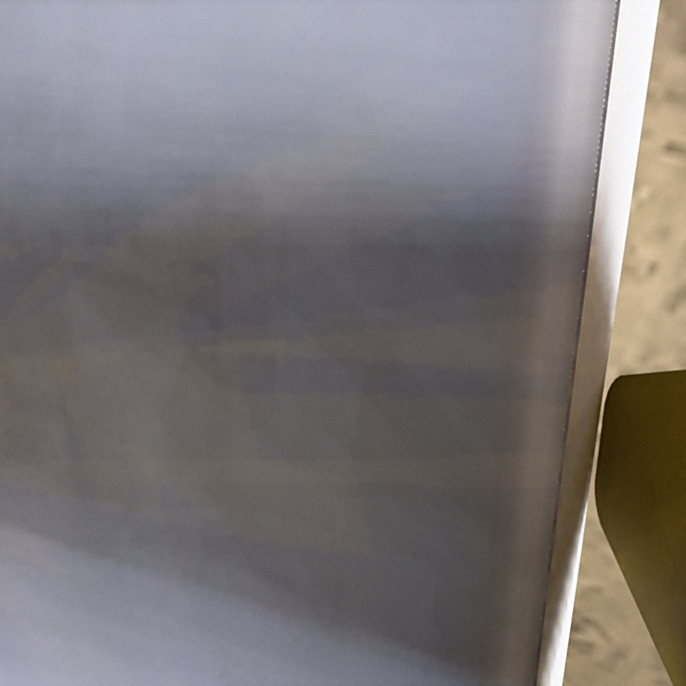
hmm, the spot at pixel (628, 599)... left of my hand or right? That's right.
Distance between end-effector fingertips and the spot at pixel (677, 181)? About 12.0 centimetres straight-line.
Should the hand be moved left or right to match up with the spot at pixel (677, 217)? Right.
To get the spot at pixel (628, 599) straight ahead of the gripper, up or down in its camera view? Down, in its own frame.
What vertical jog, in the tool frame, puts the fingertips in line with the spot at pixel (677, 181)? Shift 1.5 centimetres up.
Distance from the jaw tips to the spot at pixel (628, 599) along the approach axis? About 9.7 centimetres.
